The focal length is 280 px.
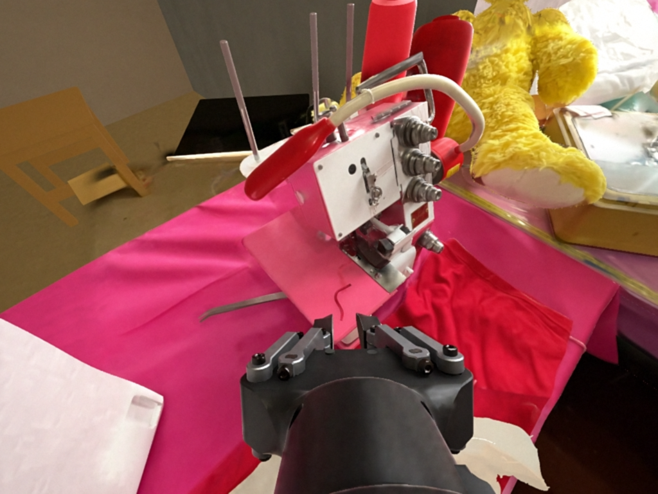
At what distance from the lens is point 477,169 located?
407 millimetres

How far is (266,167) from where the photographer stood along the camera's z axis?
21.8cm

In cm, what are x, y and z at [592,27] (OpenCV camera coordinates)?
(43.0, -35.7, 46.2)

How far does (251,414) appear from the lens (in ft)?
0.35

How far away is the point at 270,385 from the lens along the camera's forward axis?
10.8 centimetres

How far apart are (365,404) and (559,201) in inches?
15.71

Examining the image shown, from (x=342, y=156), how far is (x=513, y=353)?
0.946ft

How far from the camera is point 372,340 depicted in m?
0.16

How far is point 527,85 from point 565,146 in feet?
0.57

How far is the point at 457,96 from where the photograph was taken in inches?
8.01

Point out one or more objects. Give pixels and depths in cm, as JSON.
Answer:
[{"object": "thin grey-brown strip", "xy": [258, 301], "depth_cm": 36.8}, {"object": "yellow plush toy", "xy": [502, 98], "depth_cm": 41.3}]

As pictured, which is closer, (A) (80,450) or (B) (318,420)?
(B) (318,420)

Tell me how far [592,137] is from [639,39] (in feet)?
0.71

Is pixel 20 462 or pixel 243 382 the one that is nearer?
pixel 243 382

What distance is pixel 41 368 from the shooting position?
183 millimetres

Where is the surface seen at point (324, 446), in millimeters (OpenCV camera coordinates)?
(-1, 44, 63)

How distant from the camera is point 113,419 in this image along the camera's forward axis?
24.1cm

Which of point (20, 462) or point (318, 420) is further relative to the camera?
point (20, 462)
